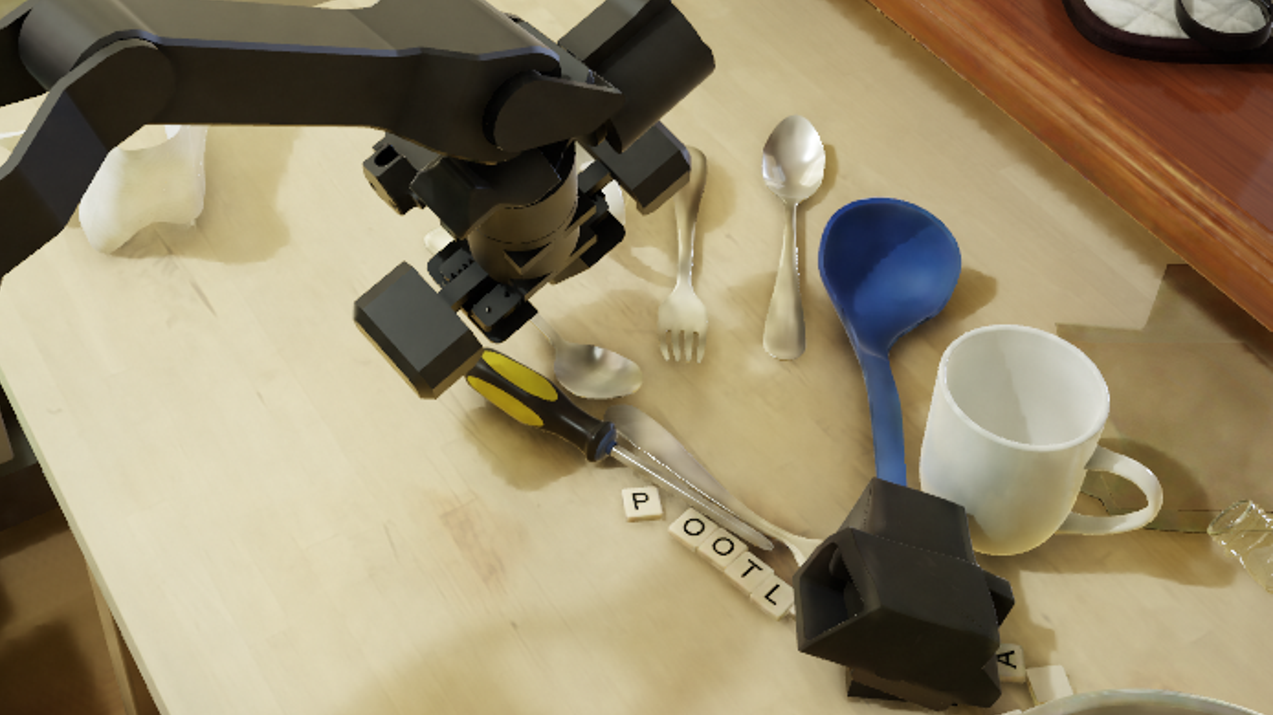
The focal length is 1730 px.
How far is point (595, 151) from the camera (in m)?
0.890
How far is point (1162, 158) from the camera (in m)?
0.895
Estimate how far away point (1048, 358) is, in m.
0.881
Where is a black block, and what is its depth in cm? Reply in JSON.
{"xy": [894, 549], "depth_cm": 81.3}
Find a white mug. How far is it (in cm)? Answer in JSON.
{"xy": [1020, 455], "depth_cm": 82.2}
